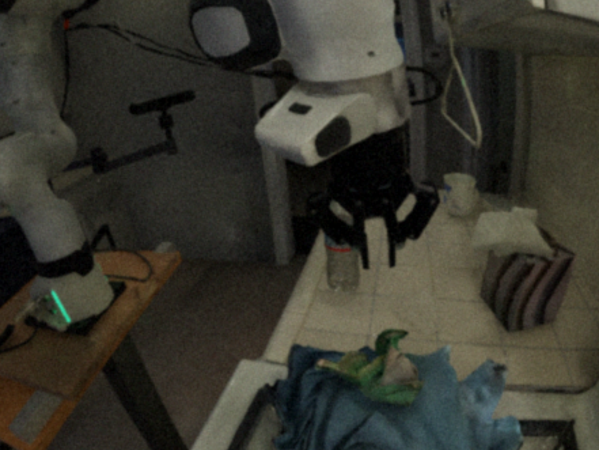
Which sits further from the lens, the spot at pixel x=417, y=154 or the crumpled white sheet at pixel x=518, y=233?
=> The spot at pixel x=417, y=154
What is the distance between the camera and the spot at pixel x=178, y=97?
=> About 81.5 cm
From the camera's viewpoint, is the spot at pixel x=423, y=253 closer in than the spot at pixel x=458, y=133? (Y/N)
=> Y
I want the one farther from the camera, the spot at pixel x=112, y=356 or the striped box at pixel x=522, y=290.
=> The spot at pixel x=112, y=356
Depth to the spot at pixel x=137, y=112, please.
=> About 74.7 cm
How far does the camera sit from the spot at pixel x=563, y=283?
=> About 47.0 cm
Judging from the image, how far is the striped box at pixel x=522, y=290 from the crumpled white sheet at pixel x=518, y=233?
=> About 9.2 cm
